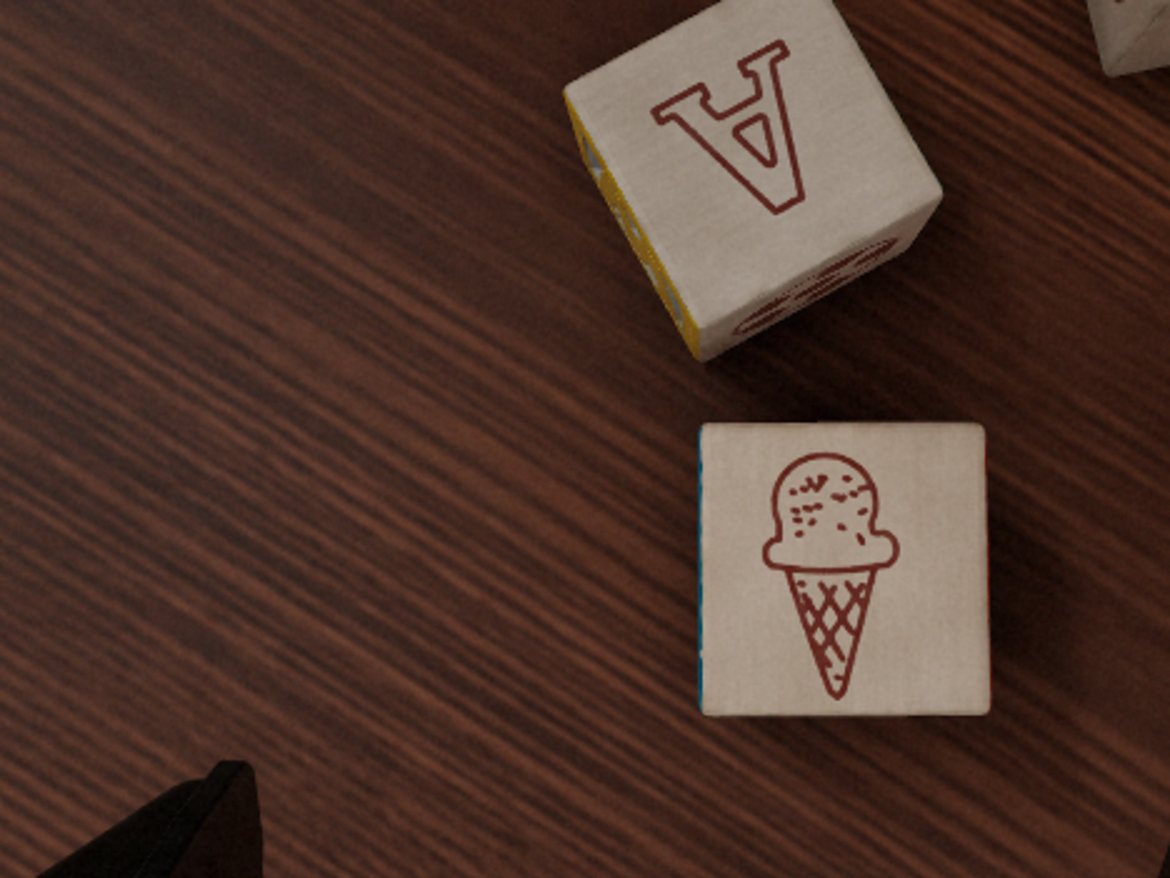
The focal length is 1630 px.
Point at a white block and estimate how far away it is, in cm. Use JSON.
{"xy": [896, 554], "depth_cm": 16.8}
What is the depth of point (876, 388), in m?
0.200
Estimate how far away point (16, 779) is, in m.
0.194
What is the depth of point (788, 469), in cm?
16.9
